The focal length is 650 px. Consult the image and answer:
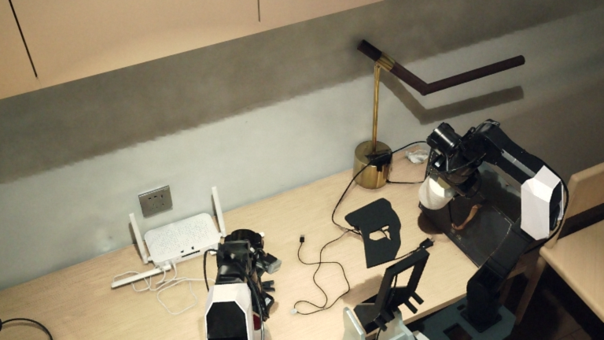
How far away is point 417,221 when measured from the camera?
1925mm

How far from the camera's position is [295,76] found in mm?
1722

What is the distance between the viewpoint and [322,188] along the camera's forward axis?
2020 millimetres

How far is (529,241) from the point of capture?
1393 millimetres

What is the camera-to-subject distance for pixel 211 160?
5.852 feet

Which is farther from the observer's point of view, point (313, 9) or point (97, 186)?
point (97, 186)

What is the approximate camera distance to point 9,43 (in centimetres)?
102.0

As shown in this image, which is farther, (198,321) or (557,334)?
(557,334)

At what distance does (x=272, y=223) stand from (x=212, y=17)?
0.880 m

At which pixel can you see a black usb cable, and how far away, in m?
(301, 238), 1.867 m

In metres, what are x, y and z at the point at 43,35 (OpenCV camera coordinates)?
(-0.415, -0.215, 1.037)

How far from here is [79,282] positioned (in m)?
1.765

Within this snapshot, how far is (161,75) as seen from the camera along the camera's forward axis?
5.027ft

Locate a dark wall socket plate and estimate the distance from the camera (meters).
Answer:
[159, 197], 1.773 meters

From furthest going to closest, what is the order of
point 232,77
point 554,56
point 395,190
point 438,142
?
point 554,56 → point 395,190 → point 232,77 → point 438,142

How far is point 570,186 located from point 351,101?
0.732m

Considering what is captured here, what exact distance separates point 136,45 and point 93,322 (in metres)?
0.865

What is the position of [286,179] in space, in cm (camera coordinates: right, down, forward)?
(-4.7, 2.8, 197.8)

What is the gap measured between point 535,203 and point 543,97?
114.1 cm

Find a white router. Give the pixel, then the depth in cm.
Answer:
(180,243), 181.5 cm
